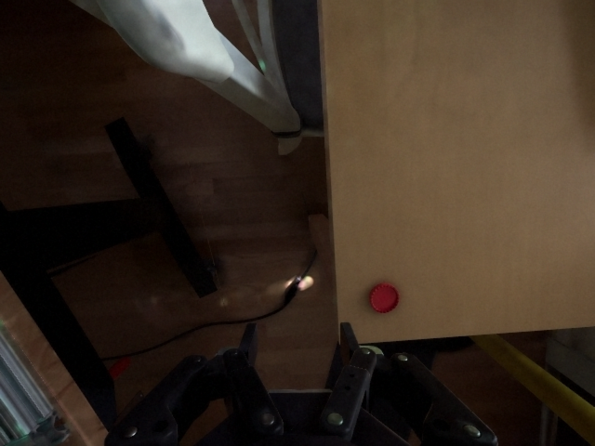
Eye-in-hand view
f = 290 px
- the depth at the point at 125,362?
A) 0.534 m
B) 1.116 m
- A) 0.534 m
- From this vantage point, how far off is the barrier post at 534,376?
A) 0.380 m
B) 0.679 m
- B) 0.679 m
- At what distance from the camera does the point at 522,322 appear?
A) 0.172 m
B) 0.326 m
- B) 0.326 m
- Tell me how far into the scene the red disc at 388,294 sits, measured from the camera.
A) 0.568 m
B) 0.314 m
C) 1.026 m
- B) 0.314 m
- Distance, the point at 522,322 to the barrier post at 534,376?
A) 0.530 m
B) 0.830 m
- A) 0.530 m
- the depth at the point at 178,196?
A) 1.033 m
B) 0.497 m
- A) 1.033 m
- What's the range from the camera to the point at 147,391?
A) 0.394 m
B) 1.141 m
C) 0.670 m
D) 0.232 m
- B) 1.141 m
- Quick one: depth of the point at 69,189?
A) 1.023 m
B) 1.547 m
C) 2.339 m
D) 0.676 m
- A) 1.023 m
